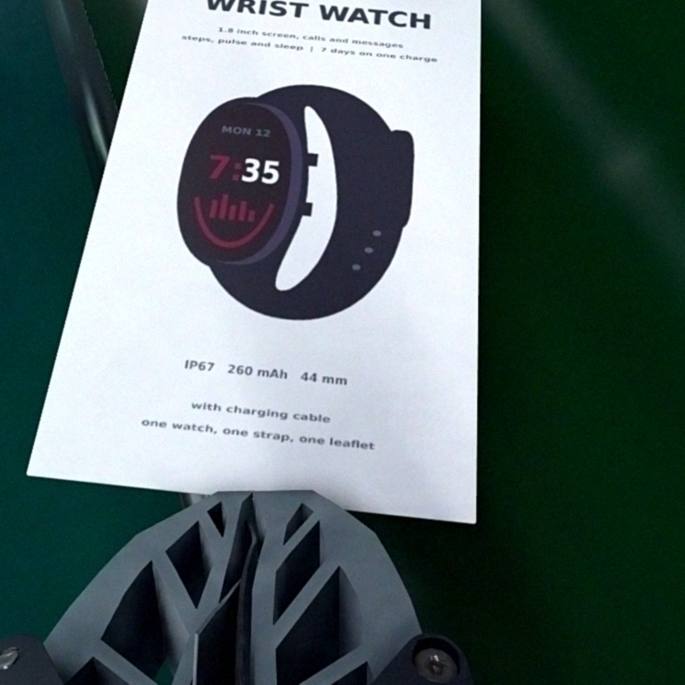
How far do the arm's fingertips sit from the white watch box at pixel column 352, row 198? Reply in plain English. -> I estimate 0.080 meters.
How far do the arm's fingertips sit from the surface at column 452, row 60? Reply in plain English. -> I estimate 0.132 meters.
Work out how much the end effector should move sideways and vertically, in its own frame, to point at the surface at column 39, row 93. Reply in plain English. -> The gripper should go 0.122 meters to the left and 0.107 meters up.
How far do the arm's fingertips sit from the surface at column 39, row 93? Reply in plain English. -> I estimate 0.237 meters.
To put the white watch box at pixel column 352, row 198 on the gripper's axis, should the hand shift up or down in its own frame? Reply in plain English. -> Move up.
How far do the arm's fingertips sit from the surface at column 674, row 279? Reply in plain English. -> I estimate 0.154 meters.
